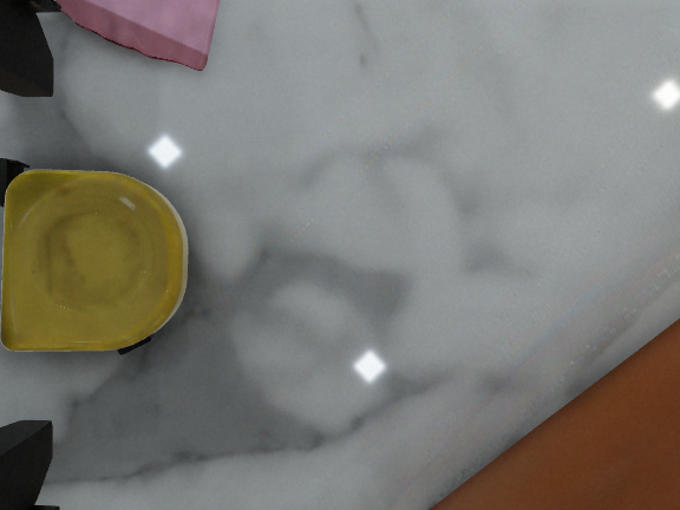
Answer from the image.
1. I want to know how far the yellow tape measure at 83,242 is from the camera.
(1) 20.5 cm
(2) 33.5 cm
(1)
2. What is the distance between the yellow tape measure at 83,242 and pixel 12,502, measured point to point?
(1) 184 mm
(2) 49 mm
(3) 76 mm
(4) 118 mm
(3)
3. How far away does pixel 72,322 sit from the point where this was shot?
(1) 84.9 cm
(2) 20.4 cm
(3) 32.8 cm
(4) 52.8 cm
(2)
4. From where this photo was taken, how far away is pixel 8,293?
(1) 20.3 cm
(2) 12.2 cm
(1)
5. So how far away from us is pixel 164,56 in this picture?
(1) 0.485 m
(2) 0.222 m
(2)
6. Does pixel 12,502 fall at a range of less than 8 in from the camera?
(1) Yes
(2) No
(1)
